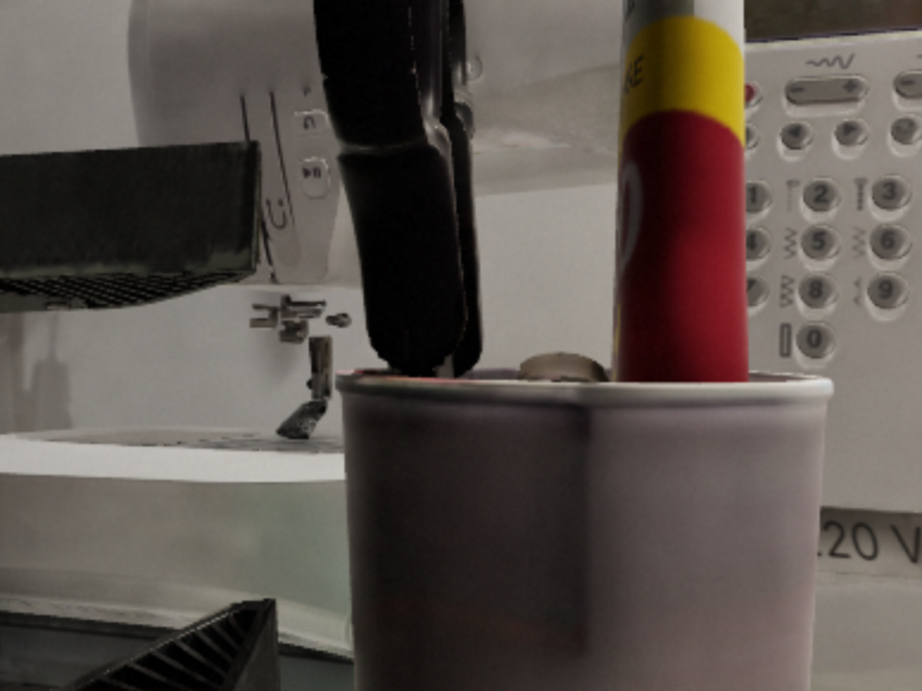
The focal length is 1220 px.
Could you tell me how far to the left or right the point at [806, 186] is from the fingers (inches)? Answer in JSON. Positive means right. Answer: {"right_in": 3.1}
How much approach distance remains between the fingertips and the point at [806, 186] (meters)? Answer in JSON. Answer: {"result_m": 0.184}
